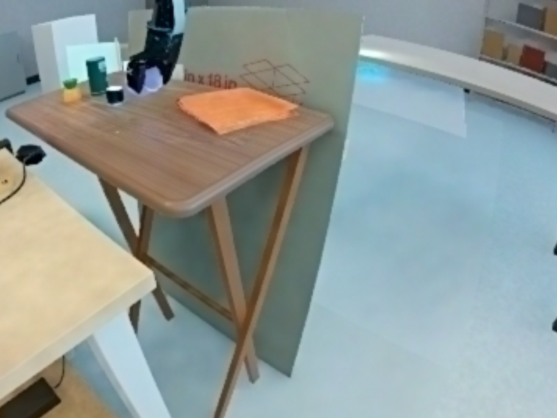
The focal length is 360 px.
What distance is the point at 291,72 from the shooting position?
575 millimetres

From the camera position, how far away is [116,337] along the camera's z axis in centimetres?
27.3

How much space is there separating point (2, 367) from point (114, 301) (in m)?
0.101

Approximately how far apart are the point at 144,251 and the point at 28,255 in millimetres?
559

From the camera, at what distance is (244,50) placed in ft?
1.996

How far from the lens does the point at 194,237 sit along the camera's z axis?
2.968ft

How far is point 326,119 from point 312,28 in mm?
151

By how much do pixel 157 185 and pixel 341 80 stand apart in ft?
1.101

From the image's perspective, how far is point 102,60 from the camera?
595 millimetres

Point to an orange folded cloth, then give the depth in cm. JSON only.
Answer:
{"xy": [222, 113], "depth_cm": 51.7}

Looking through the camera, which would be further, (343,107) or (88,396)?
(88,396)

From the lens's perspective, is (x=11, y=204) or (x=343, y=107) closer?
(x=11, y=204)

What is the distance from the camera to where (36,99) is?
639 mm

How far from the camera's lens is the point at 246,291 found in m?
0.865

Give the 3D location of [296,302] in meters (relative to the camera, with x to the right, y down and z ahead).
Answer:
(0.042, 0.208, 0.776)

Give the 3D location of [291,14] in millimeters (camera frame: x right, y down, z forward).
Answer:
(27, -318, 530)

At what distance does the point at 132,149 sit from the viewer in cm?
42.9

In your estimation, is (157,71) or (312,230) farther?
(312,230)
